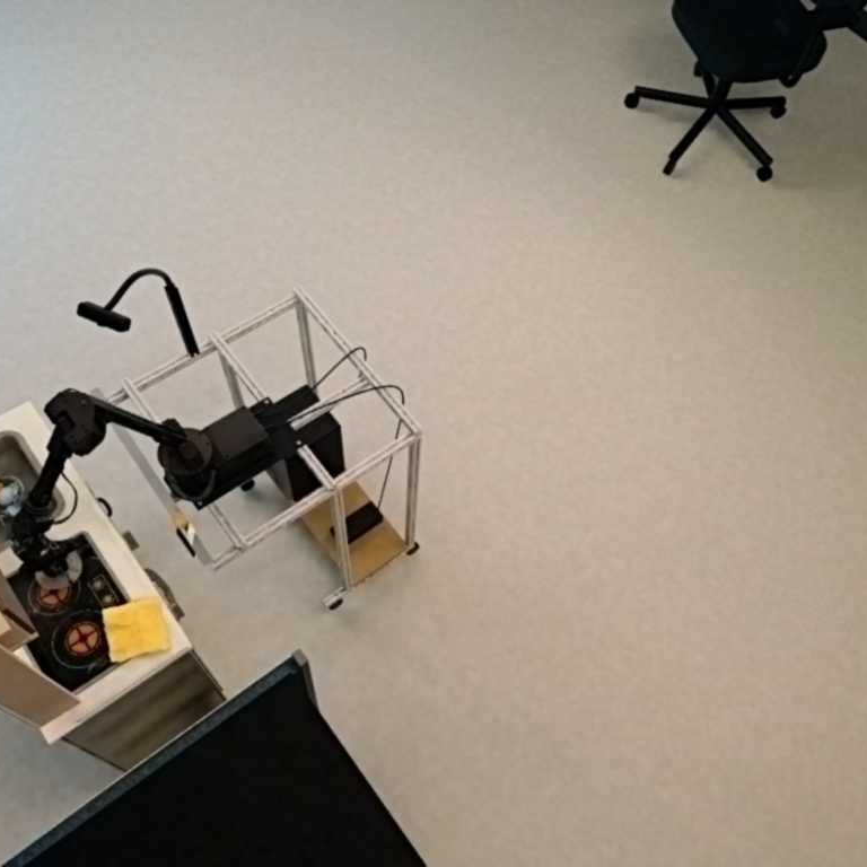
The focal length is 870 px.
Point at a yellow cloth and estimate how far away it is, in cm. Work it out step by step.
Pixel: (132, 630)
Opposite edges: (129, 603), (141, 654)
Apparent size = √((141 - 129)² + (654 - 603)²) = 52 px
Actual size ≈ 10.1 cm
Distance from the camera = focal length · actual size / apparent size = 870 · 10.1 / 52 = 169.0 cm
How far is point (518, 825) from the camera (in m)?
2.151
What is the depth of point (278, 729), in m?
1.361
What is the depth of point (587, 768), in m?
2.230
